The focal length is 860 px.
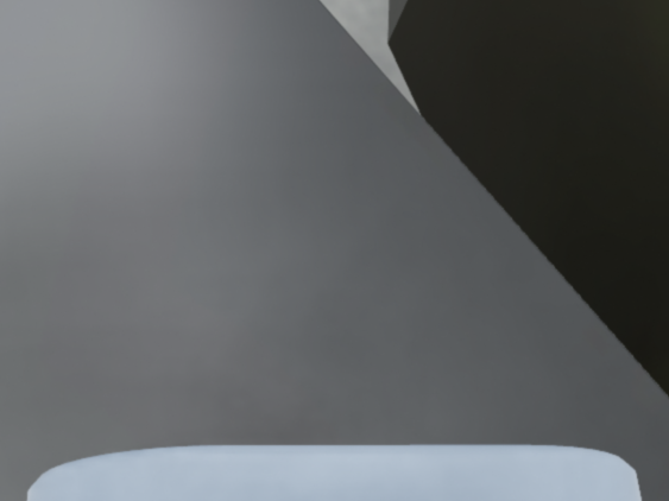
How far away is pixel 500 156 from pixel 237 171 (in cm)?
83.3

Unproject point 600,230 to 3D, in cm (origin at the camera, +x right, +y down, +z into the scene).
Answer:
(28.4, -2.1, 93.4)

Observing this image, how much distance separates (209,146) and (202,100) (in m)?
0.018

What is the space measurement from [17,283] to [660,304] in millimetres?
756

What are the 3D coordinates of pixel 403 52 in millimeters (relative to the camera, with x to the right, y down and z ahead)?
(98, -281, 1236)

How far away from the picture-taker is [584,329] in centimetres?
28.8

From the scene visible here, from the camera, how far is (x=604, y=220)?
92.3 cm

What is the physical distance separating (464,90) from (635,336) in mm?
380

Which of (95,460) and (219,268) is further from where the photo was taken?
(219,268)

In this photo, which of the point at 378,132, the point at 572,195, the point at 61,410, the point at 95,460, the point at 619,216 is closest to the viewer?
the point at 95,460

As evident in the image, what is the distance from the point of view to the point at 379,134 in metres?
0.299

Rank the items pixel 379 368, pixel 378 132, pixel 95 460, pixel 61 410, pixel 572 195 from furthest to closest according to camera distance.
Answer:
pixel 572 195, pixel 378 132, pixel 379 368, pixel 61 410, pixel 95 460

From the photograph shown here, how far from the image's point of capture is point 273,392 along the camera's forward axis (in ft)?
0.846

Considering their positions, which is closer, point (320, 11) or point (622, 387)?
point (622, 387)

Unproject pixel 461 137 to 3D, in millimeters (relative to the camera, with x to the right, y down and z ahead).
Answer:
(168, -150, 1151)

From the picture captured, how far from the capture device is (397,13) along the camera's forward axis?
4.044ft

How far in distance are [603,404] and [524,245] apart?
5.8cm

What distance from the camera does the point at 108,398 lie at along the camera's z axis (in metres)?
0.247

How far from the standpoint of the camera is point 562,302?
0.290 metres

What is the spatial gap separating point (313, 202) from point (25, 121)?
0.314 feet

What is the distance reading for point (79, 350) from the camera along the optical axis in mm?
250

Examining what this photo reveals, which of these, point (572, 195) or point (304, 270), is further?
point (572, 195)

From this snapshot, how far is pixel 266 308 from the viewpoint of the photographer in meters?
0.267
